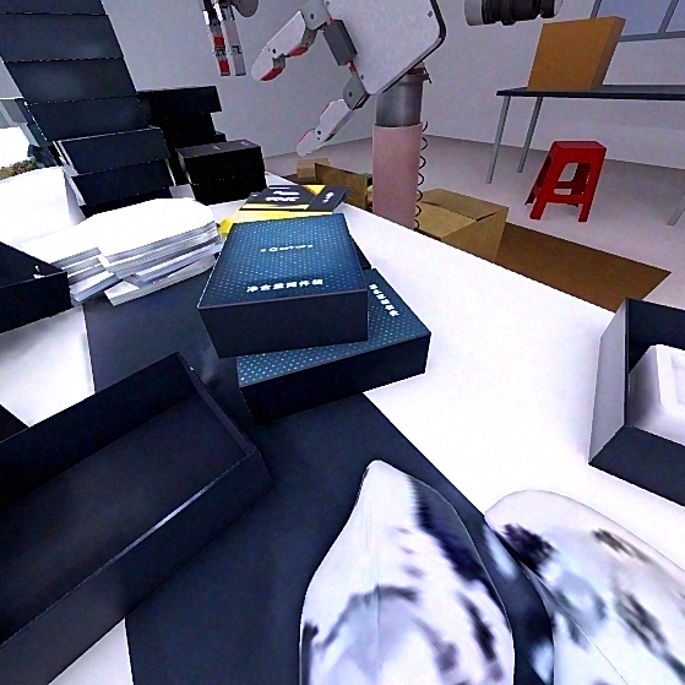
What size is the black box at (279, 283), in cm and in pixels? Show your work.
Physical size ≈ 12.7 cm
Endpoints: (203, 293), (363, 274)
Apparent size = √((363 − 203)² + (293 − 274)²) = 161 px
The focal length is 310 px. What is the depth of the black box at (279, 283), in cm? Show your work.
Distance = focal length × physical size / apparent size = 310 × 12.7 / 161 = 24.5 cm
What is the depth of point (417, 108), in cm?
92.0
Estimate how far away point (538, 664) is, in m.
0.161
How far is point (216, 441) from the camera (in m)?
0.264
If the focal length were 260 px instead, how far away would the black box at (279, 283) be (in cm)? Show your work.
Distance = focal length × physical size / apparent size = 260 × 12.7 / 161 = 20.5 cm
